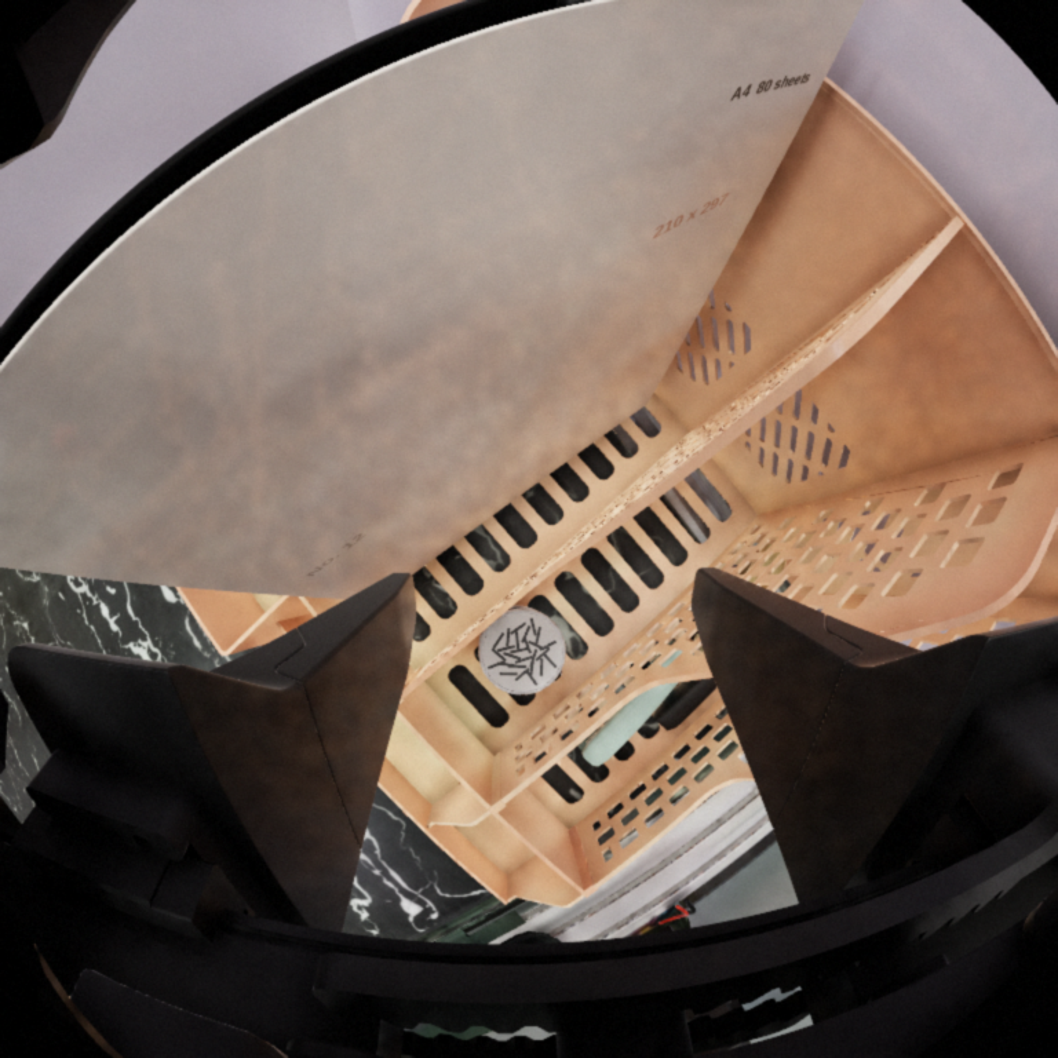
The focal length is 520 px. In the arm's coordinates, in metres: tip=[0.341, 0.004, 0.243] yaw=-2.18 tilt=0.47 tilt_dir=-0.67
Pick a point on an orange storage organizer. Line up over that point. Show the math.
Orange storage organizer: at (923, 285)
Where the gripper would land: (518, 579)
Gap right in the image: about 0.133 m
Gap up in the image: about 0.098 m
Image right, in the arm's axes = (cos(yaw), sin(yaw)) = (cos(-2.18), sin(-2.18)) = (-0.572, -0.820)
Image up, in the arm's axes = (-sin(yaw), cos(yaw)) = (0.820, -0.572)
Move = gap right * image right + gap up * image up = 0.133 * (-0.572, -0.820) + 0.098 * (0.820, -0.572) = (0.004, -0.165) m
Goal = tip + move = (0.341, 0.004) + (0.004, -0.165) = (0.345, -0.161) m
Length of the move = sqrt(0.004^2 + (-0.165)^2) = 0.165 m
Already lined up (within 0.02 m)? 0.165 >= 0.02, so no
